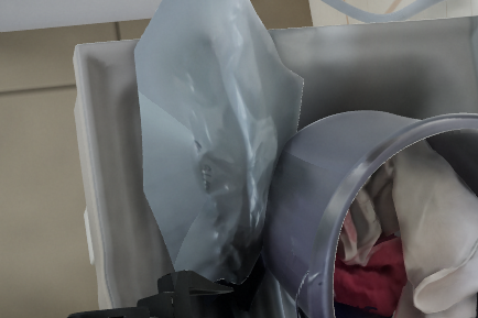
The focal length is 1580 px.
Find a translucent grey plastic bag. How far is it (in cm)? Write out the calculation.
Location: (229, 68)
Opposite edges: (142, 142), (286, 142)
Apparent size = 286 - 142 = 144 px
Actual size ~ 16.2 cm
Distance from the camera = focal length * actual size / apparent size = 1580 * 16.2 / 144 = 177.8 cm
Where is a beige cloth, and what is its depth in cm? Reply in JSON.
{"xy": [449, 220], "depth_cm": 181.2}
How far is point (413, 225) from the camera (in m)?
1.818
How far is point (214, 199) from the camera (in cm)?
175.8
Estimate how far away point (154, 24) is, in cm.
180.1
